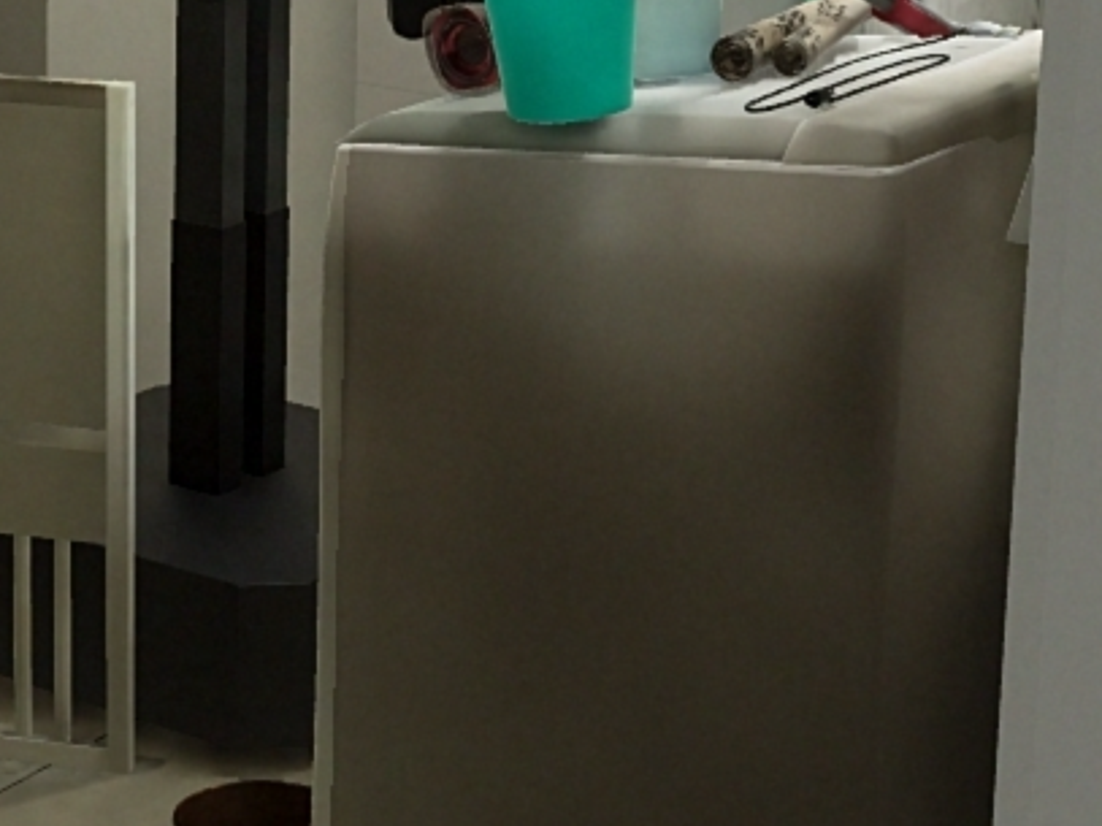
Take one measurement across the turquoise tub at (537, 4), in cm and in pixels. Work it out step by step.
True size ≈ 13.9 cm
Opposite edges: (493, 36), (635, 36)
Size in pixels = 635 - 493 = 142 px
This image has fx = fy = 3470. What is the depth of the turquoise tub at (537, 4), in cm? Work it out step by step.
Depth = focal length * true size / size in pixels = 3470 * 13.9 / 142 = 339.7 cm
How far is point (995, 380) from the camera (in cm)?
339.0
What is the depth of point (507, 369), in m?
3.441
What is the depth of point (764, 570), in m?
3.298
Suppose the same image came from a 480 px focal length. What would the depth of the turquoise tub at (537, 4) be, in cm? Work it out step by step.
Depth = focal length * true size / size in pixels = 480 * 13.9 / 142 = 47.0 cm
